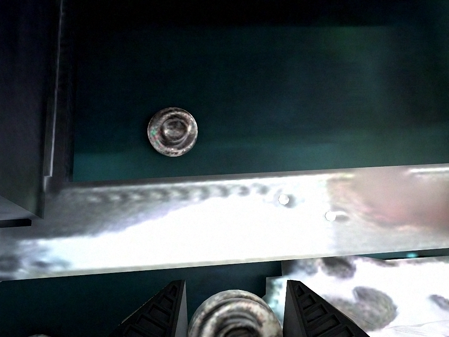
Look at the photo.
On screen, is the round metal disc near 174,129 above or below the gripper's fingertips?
above

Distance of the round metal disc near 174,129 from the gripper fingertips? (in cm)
about 14.3 centimeters

